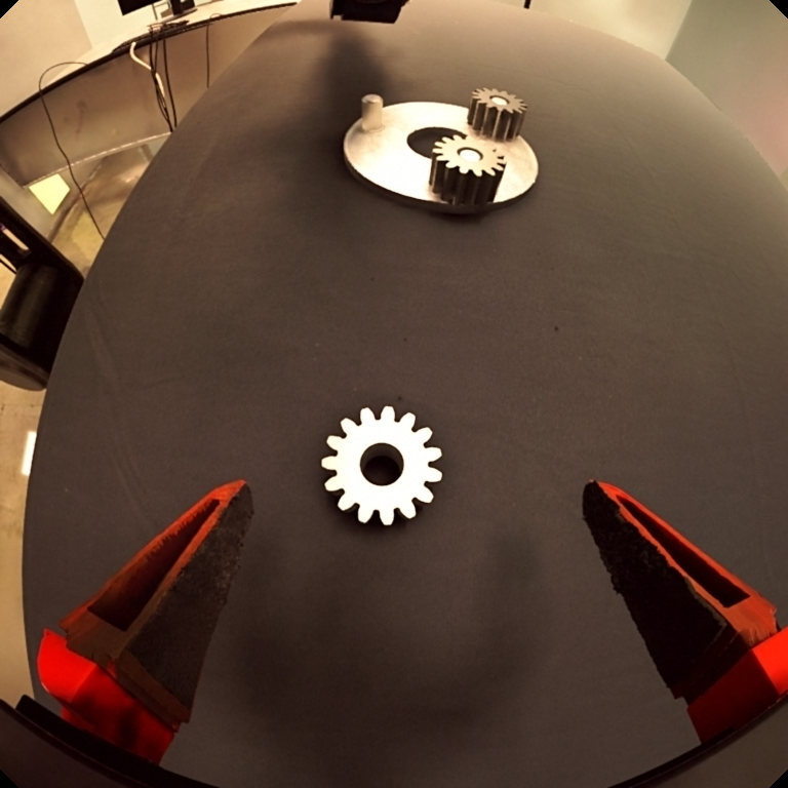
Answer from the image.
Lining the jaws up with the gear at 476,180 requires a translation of 3.6 centimeters to the right and 10.4 centimeters up.
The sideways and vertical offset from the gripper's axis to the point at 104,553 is 14.7 centimeters to the left and 5.7 centimeters down.
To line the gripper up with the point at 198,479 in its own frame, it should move 9.4 centimeters to the left and 2.7 centimeters down.
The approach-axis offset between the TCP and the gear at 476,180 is 11.8 centimeters.
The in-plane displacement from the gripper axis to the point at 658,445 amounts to 12.9 centimeters to the right and 2.1 centimeters down.
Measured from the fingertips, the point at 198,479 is 10.5 centimeters away.
